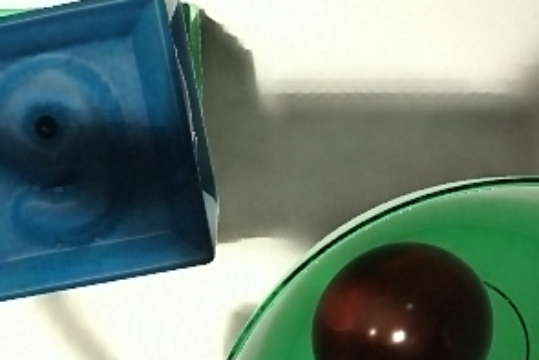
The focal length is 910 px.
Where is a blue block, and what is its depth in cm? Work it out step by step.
Position in the image: (13, 127)
Endpoints: (28, 11), (83, 286)
Size in the image = √((83 − 28)² + (286 − 11)²) = 280 px
Real size ≈ 5.4 cm
Depth = focal length × real size ÷ size in the image = 910 × 5.4 ÷ 280 = 17.6 cm
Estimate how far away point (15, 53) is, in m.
0.174
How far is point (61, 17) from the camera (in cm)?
16.8
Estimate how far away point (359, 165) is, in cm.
28.4
